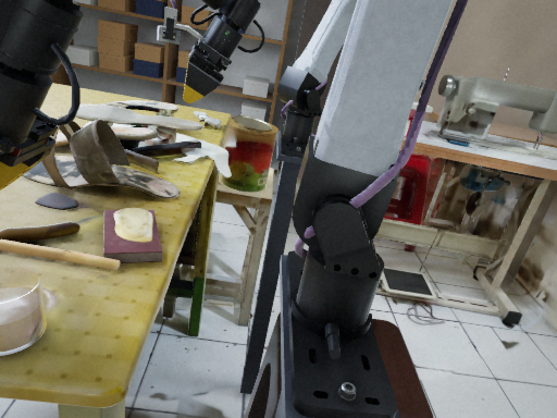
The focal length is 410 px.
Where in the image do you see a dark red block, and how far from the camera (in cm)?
(138, 255), 41.6 cm

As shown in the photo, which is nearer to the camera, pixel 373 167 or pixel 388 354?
pixel 373 167

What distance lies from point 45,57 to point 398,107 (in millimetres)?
240

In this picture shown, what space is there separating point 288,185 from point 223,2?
404mm

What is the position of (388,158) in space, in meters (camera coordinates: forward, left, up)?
(0.264, -0.072, 0.033)

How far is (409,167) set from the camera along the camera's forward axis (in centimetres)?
215.8

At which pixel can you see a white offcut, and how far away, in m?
[224,169], 0.801 m

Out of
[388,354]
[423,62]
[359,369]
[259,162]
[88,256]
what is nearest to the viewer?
[423,62]

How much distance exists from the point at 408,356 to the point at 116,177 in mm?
638

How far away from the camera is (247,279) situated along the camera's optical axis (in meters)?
1.389

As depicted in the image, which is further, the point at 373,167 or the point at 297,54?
the point at 297,54

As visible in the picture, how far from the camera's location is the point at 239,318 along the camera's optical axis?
57.44 inches

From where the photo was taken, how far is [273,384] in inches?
28.73

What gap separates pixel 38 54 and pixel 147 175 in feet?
1.046

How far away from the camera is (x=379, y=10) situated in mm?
238

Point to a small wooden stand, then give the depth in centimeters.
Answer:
[236, 286], 157.2 centimeters

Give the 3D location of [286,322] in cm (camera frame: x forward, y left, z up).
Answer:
(34.6, -0.7, -9.7)

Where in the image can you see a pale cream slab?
(134, 223)

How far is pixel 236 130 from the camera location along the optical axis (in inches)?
47.57

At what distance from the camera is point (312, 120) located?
86.4cm

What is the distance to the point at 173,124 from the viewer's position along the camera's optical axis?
75.6 cm

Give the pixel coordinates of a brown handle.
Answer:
[8, 232]
